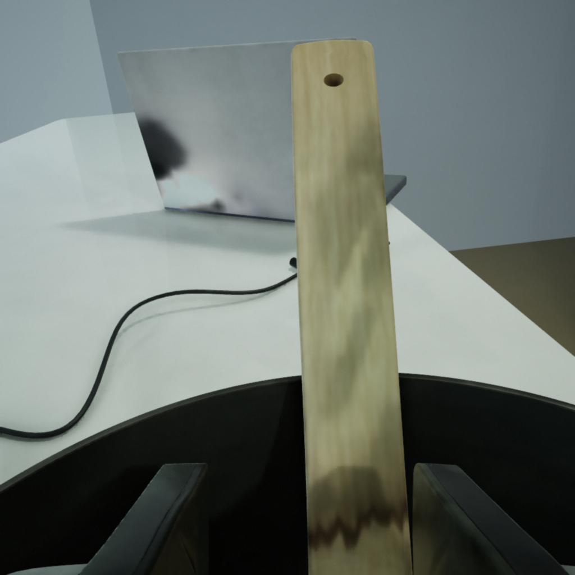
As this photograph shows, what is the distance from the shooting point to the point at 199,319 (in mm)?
426

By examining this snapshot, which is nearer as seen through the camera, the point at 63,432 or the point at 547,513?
the point at 547,513

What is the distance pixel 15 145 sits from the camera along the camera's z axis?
1.315 m

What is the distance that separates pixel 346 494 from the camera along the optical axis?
0.317 feet

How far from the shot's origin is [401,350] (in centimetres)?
36.6

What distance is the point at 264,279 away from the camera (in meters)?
0.489

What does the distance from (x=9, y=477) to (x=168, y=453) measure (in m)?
0.226

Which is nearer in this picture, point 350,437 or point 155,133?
point 350,437

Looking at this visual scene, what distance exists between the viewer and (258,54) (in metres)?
0.519

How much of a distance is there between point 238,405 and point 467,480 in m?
0.056

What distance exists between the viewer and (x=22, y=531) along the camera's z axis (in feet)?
0.305

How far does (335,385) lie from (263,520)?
45mm

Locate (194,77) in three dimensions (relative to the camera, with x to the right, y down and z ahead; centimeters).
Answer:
(-10.7, -24.2, 56.7)

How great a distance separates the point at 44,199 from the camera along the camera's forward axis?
811 mm

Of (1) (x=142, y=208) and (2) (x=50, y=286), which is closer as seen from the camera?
(2) (x=50, y=286)

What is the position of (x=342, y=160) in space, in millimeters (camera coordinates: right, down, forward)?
(15, -34, 131)

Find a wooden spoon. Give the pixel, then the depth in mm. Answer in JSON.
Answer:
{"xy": [341, 293], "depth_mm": 114}

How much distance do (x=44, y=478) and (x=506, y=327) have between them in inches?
14.28
